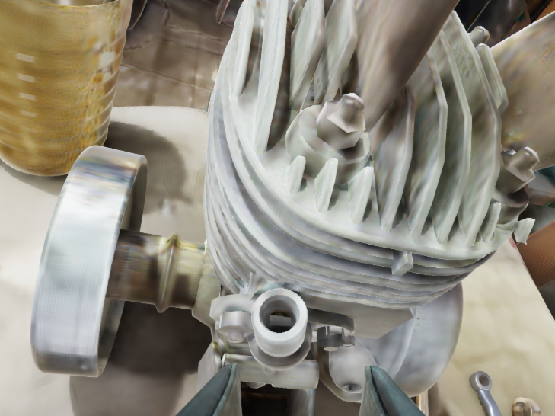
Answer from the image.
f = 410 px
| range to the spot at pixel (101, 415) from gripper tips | 22cm. |
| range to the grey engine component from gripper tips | 4cm. |
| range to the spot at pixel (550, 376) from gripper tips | 41cm. |
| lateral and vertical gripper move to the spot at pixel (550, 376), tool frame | Right 24cm, down 22cm. |
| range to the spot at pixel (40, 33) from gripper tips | 26cm. |
